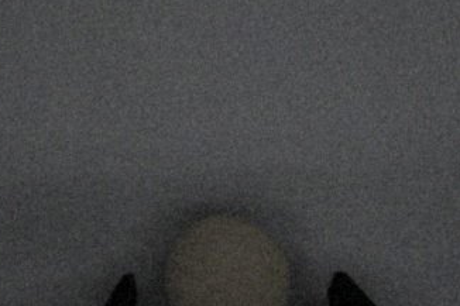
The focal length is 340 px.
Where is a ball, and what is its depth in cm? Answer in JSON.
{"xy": [210, 295], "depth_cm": 9.2}
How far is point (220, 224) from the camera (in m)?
0.104
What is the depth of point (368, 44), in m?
0.151
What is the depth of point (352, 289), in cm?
10.4
